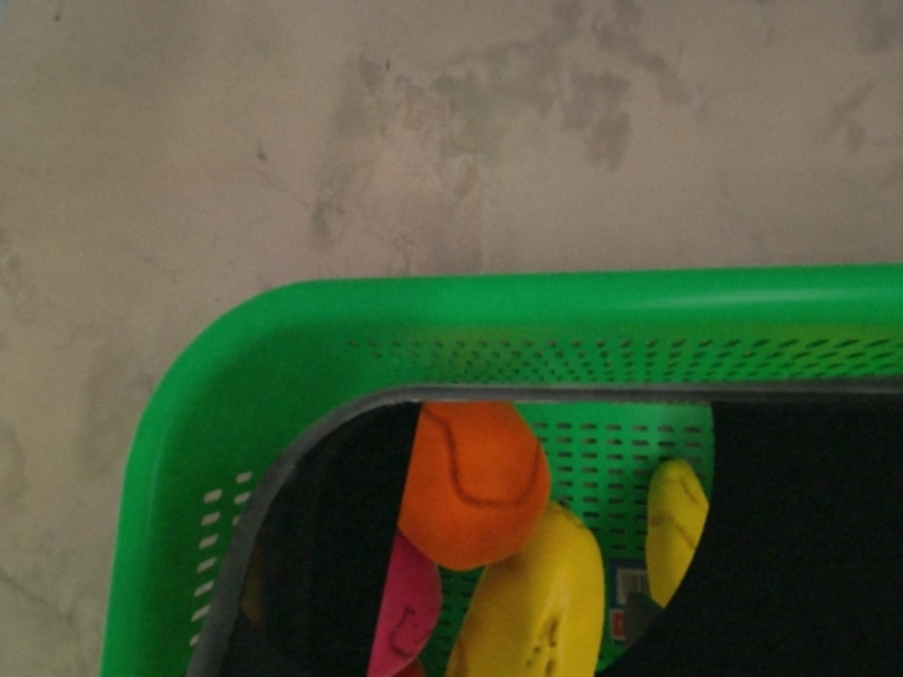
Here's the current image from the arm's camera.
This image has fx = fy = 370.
> Looking at the image, does the spot at <771, 37> sit to the right of the end effector?
yes
> tcp to the spot at <452, 576> along the approach axis, how far
Tell me briefly.
Something like 2.9 in.
> How far up or down in the gripper frame must the TCP shift to be aligned with the spot at <771, 37>? Answer in a sentence.
It's 8.0 in up.
> What lateral offset separates the spot at <72, 528> from the gripper's fingertips? Answer in a sentence.
It's 9.3 in left.
> aligned with the spot at <452, 576> within 1 in?
no
